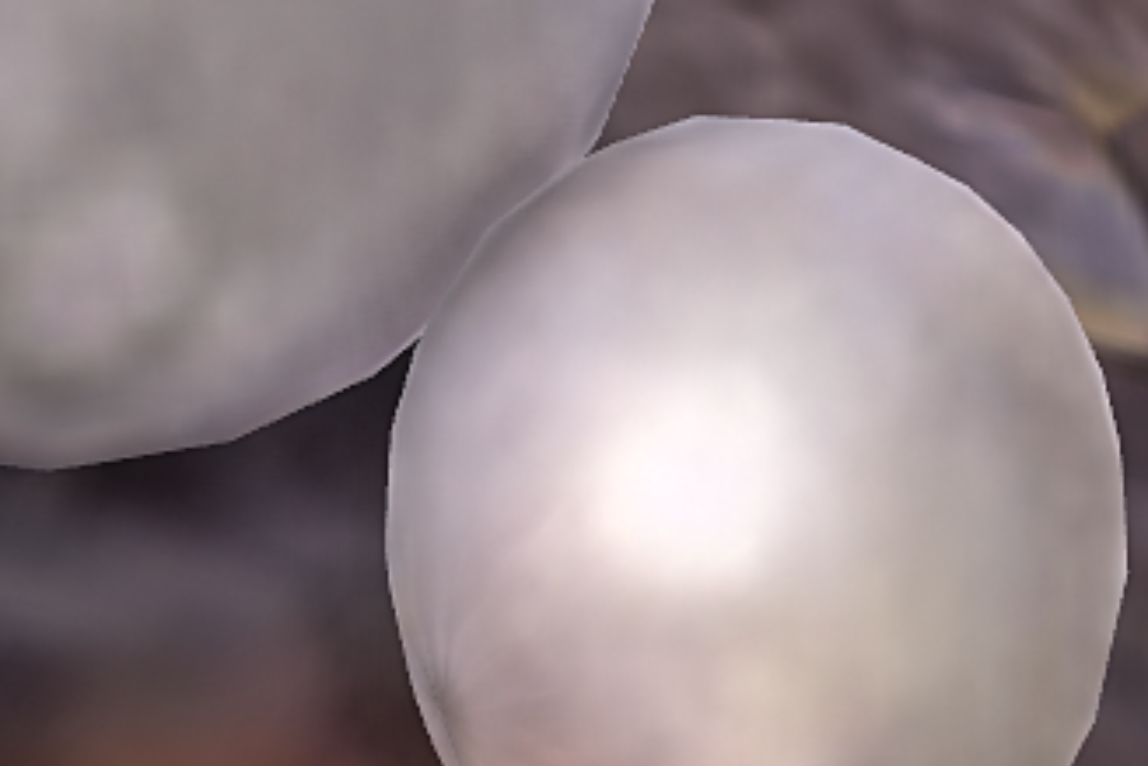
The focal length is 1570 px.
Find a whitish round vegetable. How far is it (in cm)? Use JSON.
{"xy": [817, 659], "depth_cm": 10.0}
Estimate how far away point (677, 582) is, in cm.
10.0
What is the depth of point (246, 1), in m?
0.10
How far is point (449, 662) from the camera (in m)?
0.11
